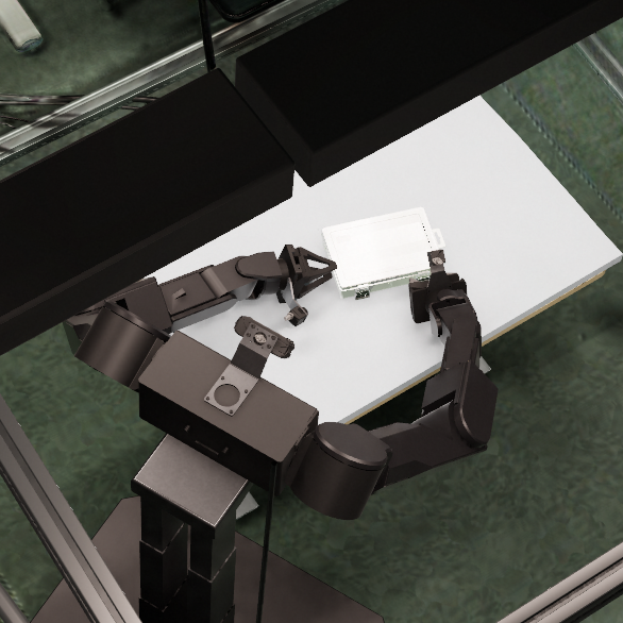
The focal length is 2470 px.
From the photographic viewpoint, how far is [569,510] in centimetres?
499.8

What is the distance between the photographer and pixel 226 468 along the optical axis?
3839 millimetres

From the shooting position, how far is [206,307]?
4.316m

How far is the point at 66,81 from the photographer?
5.476 metres

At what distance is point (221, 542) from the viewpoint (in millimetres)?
3918

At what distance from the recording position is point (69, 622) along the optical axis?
455.6cm

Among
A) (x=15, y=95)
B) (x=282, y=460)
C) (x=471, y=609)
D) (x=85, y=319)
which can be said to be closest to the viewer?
(x=282, y=460)

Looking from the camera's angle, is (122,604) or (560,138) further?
(560,138)

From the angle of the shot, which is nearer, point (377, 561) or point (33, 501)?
point (33, 501)

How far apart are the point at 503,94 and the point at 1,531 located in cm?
152.1

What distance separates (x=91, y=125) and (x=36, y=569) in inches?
42.05

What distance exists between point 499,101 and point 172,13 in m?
0.765

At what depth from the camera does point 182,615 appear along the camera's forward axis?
4334 mm

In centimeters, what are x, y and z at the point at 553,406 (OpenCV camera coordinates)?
(50.2, 19.7, 511.9)

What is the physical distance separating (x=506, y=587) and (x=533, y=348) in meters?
0.555

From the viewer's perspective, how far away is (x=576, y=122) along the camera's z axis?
5.488 meters

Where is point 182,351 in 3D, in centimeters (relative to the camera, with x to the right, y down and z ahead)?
(-19.9, 6.2, 380.8)
